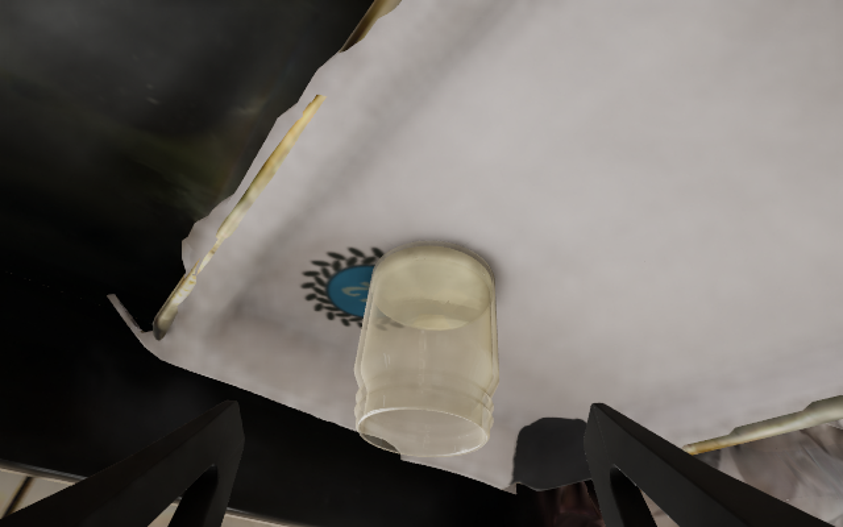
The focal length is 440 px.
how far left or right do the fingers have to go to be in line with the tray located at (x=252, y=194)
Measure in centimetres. left 5.3 centimeters
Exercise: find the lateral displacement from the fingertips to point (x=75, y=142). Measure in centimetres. left 14.8 centimeters
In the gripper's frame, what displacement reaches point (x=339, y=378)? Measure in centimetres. left 4.7 centimeters; down 9.2 centimeters; forward 13.5 centimeters
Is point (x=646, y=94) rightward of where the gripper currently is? yes
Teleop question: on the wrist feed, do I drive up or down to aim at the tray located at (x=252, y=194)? up
